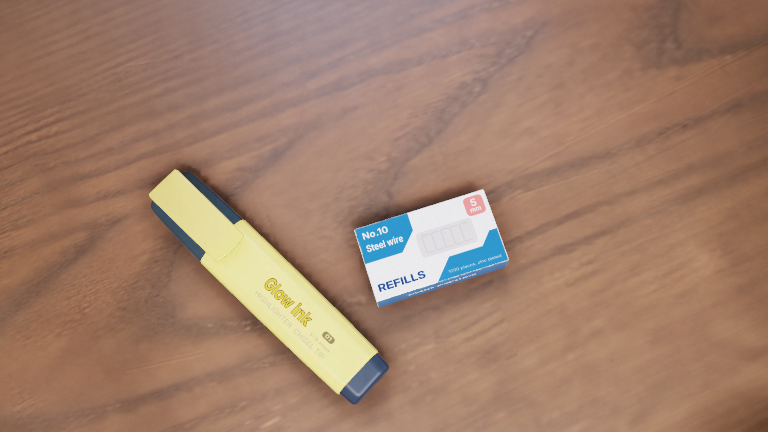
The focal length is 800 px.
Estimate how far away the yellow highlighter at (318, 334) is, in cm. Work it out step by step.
True size ≈ 7.5 cm
Opposite edges: (232, 251), (372, 386)
Apparent size = √((372 - 232)² + (386 - 251)²) = 194 px
Distance from the camera = focal length × true size / apparent size = 800 × 7.5 / 194 = 30.9 cm
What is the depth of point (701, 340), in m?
0.309
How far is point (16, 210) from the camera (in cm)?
33.5
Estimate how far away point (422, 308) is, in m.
0.317
